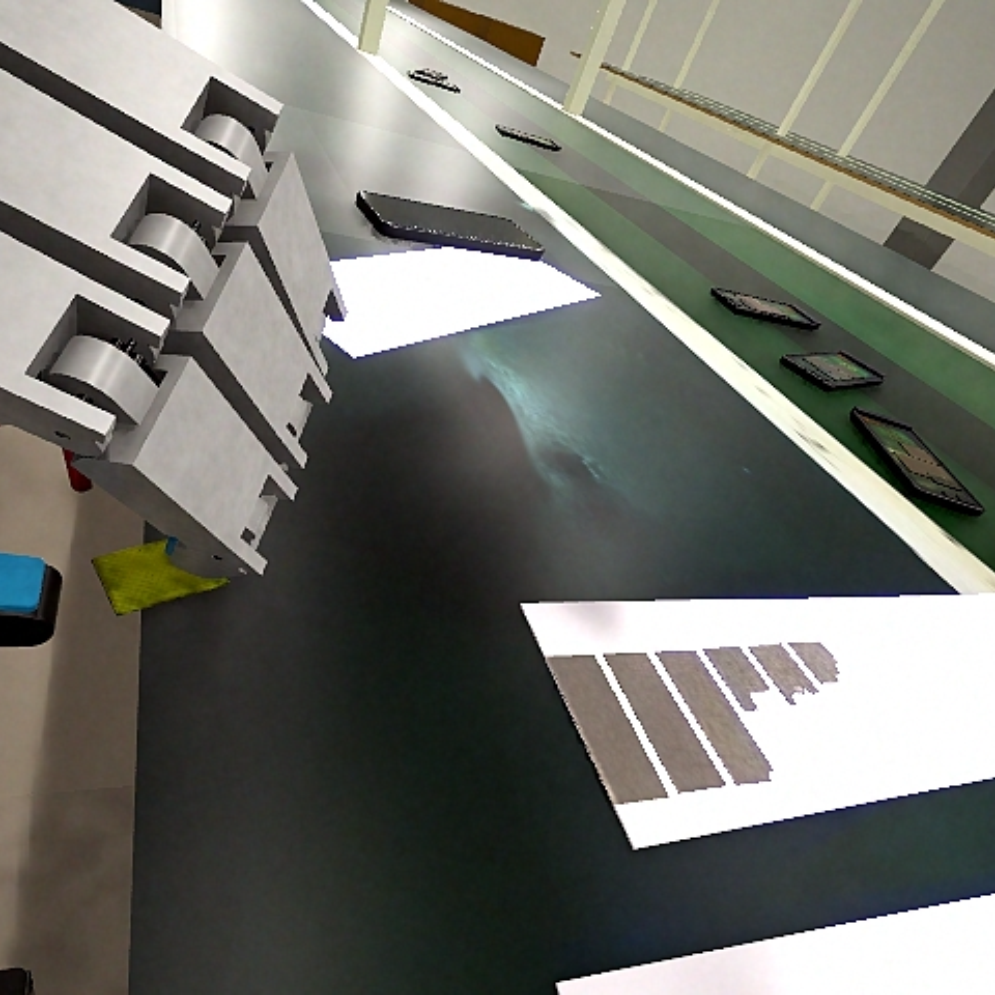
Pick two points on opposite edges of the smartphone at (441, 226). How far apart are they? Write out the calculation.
Real size ≈ 16.8 cm
Edges: (361, 211), (540, 245)
Apparent size = sqrt((540 - 361)^2 + (245 - 211)^2) = 182 px
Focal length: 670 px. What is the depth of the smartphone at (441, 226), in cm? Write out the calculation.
Distance = focal length * real size / apparent size = 670 * 16.8 / 182 = 61.8 cm
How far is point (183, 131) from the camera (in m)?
0.140
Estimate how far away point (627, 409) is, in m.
0.424
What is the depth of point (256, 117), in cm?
15.5
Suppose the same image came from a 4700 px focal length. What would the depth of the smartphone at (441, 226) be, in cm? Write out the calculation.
Distance = focal length * real size / apparent size = 4700 * 16.8 / 182 = 433.8 cm
